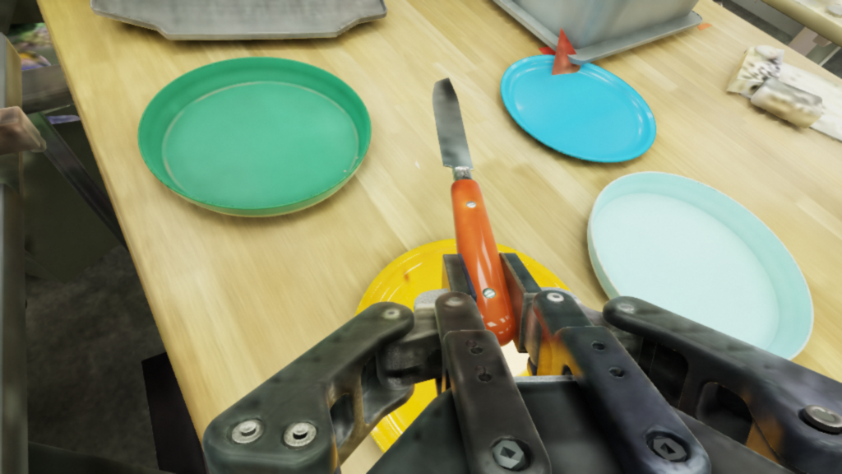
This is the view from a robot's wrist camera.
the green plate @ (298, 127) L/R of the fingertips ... left
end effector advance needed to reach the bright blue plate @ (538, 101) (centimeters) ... 32.5
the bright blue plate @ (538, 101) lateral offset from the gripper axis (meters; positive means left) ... -0.119
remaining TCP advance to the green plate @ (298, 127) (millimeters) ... 243
